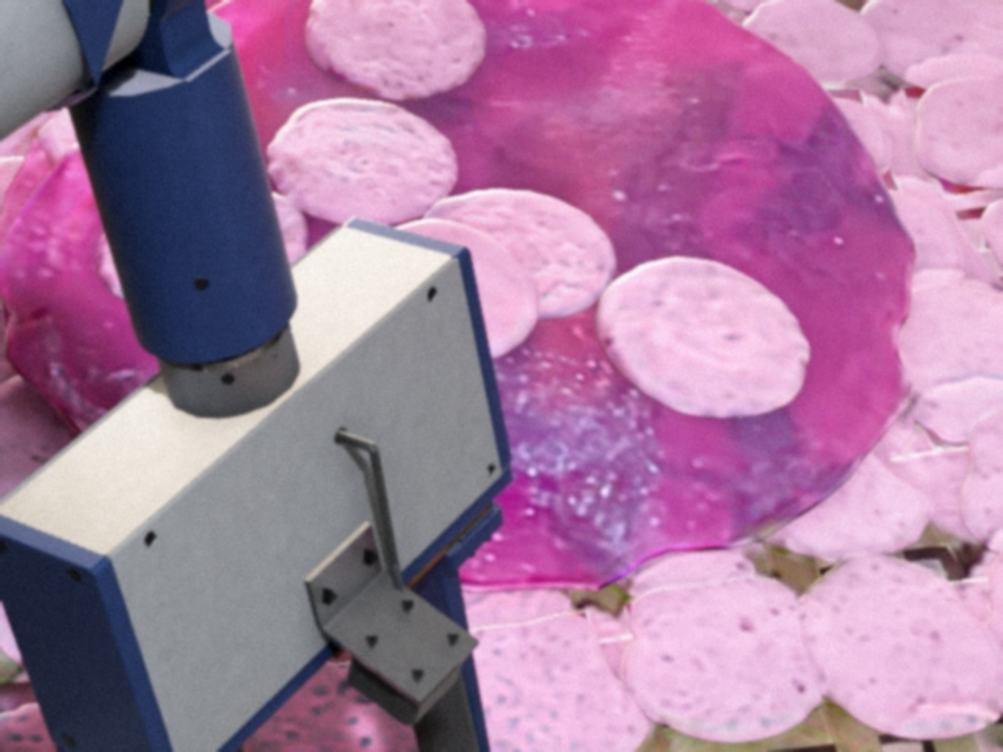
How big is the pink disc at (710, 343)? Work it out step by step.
Real size ≈ 8.6 cm
Opposite edges: (604, 290), (800, 388)
Size in the image = √((800 - 604)² + (388 - 290)²) = 219 px
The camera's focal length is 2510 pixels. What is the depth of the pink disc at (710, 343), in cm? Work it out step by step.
Distance from the camera = focal length · real size / size in the image = 2510 · 8.6 / 219 = 98.6 cm
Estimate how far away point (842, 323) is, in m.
1.014
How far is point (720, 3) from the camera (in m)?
1.190
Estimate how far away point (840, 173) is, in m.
1.073
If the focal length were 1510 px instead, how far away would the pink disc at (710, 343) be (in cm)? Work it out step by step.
Distance from the camera = focal length · real size / size in the image = 1510 · 8.6 / 219 = 59.3 cm
